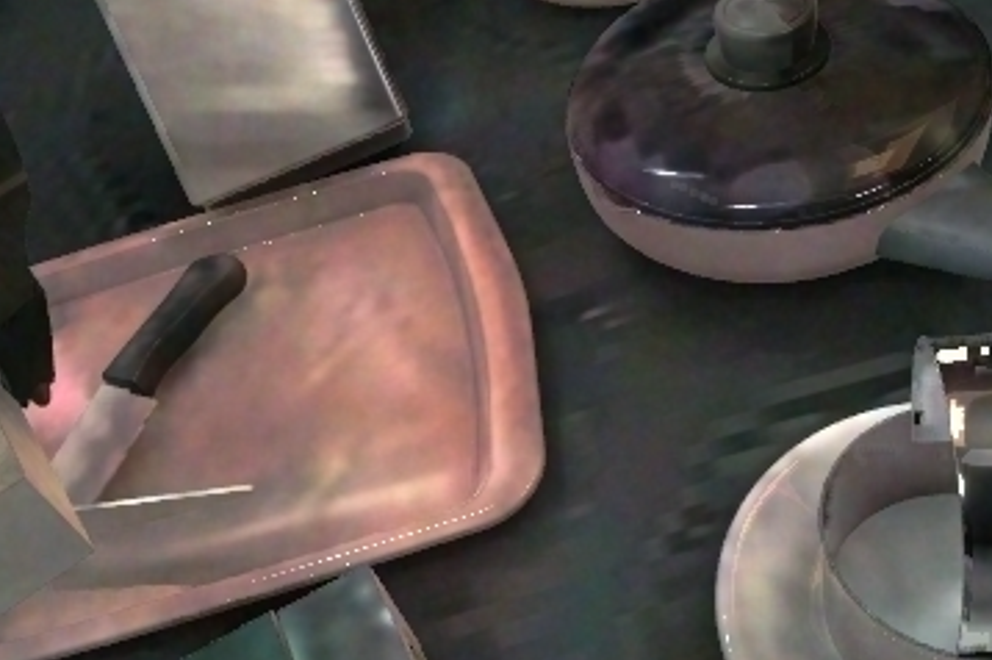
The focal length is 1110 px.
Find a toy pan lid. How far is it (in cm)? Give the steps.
Pixel: (691, 103)
Edges: (568, 92), (991, 92)
Span in pixels = 991 − 568 = 423 px
Actual span ≈ 11.0 cm
Depth = focal length × actual span / span in pixels = 1110 × 11.0 / 423 = 28.9 cm
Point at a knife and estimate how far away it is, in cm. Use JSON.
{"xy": [195, 292], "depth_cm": 34.0}
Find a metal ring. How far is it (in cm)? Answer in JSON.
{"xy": [962, 378], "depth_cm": 17.9}
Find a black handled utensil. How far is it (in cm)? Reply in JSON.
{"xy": [117, 517], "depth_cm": 28.1}
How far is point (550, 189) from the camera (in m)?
0.354
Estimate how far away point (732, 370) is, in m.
0.289
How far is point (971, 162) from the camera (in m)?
0.280
